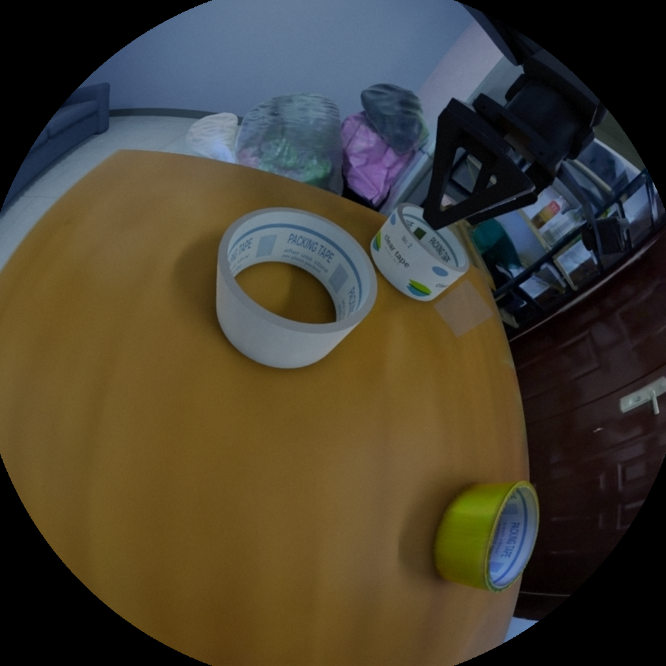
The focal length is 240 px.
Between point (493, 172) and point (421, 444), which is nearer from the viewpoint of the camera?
point (493, 172)

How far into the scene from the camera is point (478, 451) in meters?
0.167

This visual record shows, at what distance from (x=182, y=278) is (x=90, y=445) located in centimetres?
11.4

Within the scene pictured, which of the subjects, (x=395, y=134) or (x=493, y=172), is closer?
(x=493, y=172)

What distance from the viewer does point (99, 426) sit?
0.251 feet

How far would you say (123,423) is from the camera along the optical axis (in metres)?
0.084

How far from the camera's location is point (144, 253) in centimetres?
12.7

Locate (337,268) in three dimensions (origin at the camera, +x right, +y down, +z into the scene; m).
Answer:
(0.003, -0.043, 0.159)

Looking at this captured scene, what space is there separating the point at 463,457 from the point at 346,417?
0.110 m

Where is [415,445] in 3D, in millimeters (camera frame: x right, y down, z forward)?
(56, 76, 147)

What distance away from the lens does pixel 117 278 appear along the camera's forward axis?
0.112 metres

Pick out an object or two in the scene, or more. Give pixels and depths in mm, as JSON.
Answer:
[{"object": "yellow tape roll", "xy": [492, 525], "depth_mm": 90}, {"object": "plain white tape roll", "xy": [310, 242], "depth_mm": 154}]

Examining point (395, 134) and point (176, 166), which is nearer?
point (176, 166)

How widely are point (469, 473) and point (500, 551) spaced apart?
87 millimetres

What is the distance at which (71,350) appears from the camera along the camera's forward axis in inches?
3.21

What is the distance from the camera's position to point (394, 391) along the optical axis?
16.0 cm

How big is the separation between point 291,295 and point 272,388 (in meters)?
0.065

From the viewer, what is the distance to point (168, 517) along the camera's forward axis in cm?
7.4
